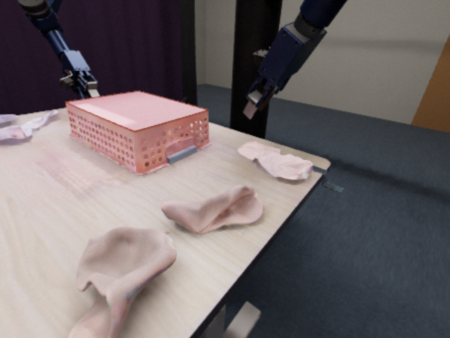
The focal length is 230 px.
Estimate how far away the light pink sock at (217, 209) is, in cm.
34.1
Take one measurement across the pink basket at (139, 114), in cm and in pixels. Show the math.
Actual size ≈ 30.0 cm
Opposite edges: (78, 141), (208, 123)
Size in pixels = √((208 - 78)² + (141 - 123)²) = 131 px
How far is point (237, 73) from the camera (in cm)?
84.9
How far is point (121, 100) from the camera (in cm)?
56.2
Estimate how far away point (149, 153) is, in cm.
42.5
